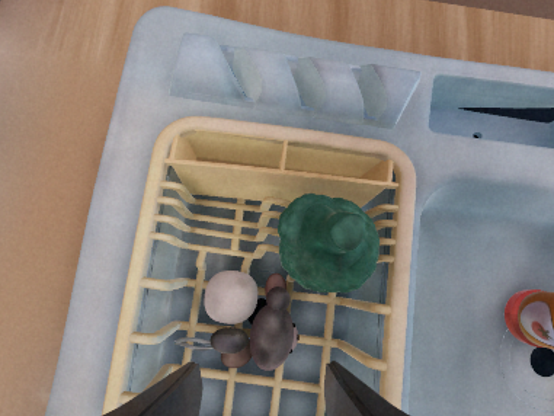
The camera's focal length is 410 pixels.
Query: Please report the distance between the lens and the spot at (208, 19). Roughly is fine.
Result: ~22 centimeters
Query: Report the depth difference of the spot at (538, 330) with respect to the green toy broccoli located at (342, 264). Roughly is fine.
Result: ~4 centimeters
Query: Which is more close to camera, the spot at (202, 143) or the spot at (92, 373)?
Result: the spot at (92, 373)
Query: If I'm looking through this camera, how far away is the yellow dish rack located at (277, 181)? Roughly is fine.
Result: ~21 centimeters
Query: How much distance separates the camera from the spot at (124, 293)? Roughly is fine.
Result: ~18 centimeters
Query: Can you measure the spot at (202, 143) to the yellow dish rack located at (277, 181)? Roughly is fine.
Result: ~5 centimeters
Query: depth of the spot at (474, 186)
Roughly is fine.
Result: ~22 centimeters
